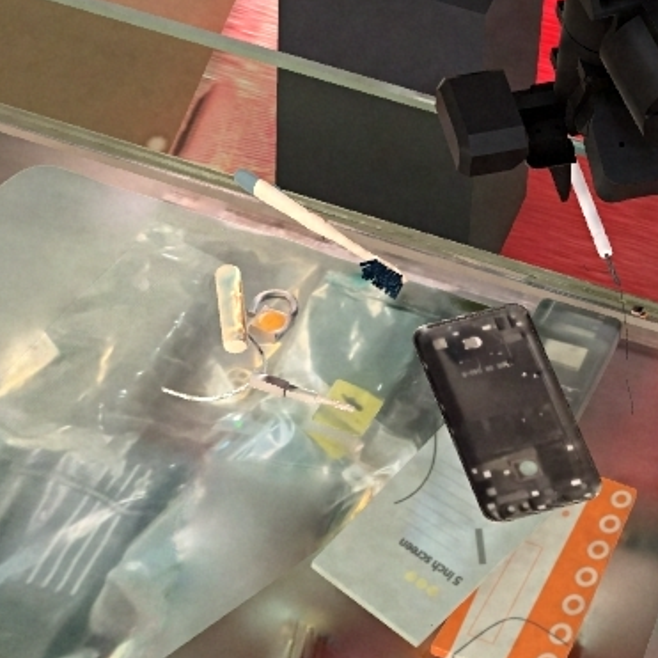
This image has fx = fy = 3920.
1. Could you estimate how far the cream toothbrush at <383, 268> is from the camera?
Around 7.6 ft.
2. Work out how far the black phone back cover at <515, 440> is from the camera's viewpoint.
7.4 ft or so.
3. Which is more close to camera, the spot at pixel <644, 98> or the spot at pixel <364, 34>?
The spot at pixel <644, 98> is in front.
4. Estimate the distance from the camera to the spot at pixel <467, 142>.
Depth: 7.4 ft.
